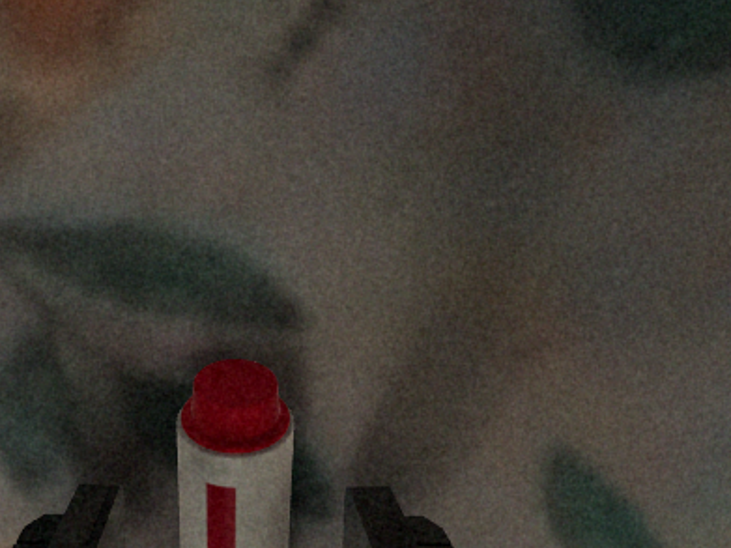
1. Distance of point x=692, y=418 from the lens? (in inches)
6.3 in
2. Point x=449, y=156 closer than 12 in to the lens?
Yes
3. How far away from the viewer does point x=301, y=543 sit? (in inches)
6.5 in
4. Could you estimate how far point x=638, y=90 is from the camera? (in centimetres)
13.1 cm
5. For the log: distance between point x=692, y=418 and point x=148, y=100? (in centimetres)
10.0 cm
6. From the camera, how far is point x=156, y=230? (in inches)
5.2 in
